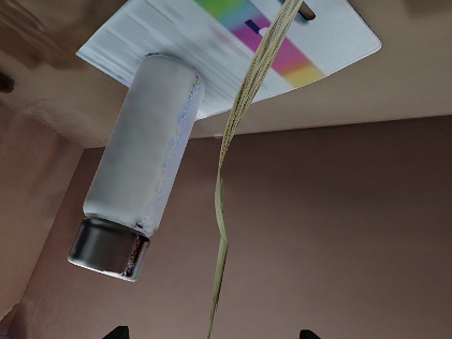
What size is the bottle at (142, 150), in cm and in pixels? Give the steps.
Actual size ≈ 15.0 cm
Opposite edges: (117, 226), (174, 58)
Size in pixels = √((174 − 117)² + (226 − 58)²) = 177 px
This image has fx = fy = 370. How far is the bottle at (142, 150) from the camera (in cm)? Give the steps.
Depth = focal length × actual size ÷ size in pixels = 370 × 15.0 ÷ 177 = 31.4 cm
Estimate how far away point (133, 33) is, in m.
0.31
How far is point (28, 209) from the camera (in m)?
0.62
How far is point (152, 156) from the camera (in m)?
0.30
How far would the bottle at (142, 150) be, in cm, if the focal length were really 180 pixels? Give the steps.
Depth = focal length × actual size ÷ size in pixels = 180 × 15.0 ÷ 177 = 15.3 cm
